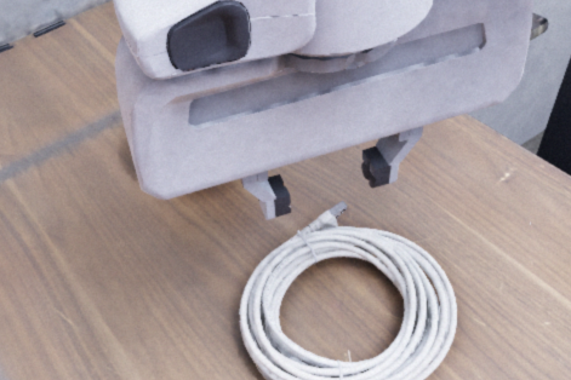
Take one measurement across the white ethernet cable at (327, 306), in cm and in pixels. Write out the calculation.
Actual size ≈ 14.8 cm
Edges: (258, 265), (435, 370)
Apparent size = sqrt((435 - 258)^2 + (370 - 265)^2) = 206 px
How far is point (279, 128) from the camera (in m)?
0.28
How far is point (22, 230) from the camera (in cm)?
53.6
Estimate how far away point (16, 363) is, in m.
0.45
